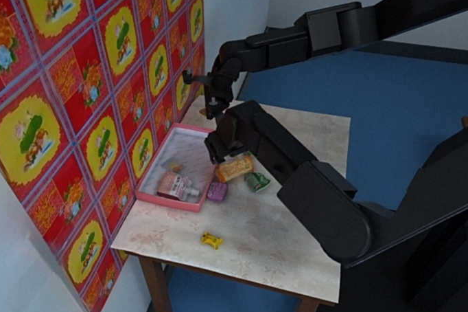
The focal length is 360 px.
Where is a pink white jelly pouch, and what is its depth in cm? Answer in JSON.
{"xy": [177, 184], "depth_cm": 92.6}
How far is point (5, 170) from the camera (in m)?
0.483
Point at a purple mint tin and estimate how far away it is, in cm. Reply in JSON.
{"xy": [219, 194], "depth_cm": 92.8}
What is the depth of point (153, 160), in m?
0.994
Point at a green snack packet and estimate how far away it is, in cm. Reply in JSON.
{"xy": [254, 179], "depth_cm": 94.5}
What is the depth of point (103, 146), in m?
0.725
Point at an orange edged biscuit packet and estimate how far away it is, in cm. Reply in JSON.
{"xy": [240, 166], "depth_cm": 97.9}
